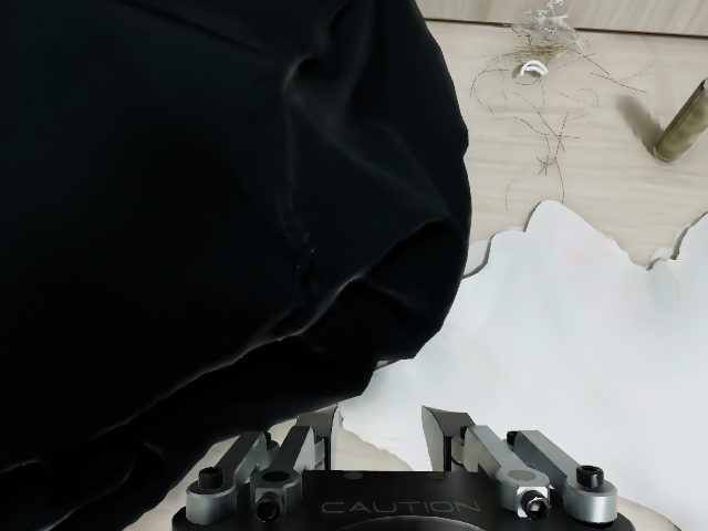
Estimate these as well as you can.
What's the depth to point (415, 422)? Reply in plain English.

Relative to the camera, point (415, 422) sits at a depth of 0.278 m.

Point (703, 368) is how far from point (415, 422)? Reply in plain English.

The direct distance between point (415, 422) and point (703, 368) works out to 0.151 m.

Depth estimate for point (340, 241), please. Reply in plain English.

Along the camera's viewing axis, point (340, 241) is 0.236 m out.

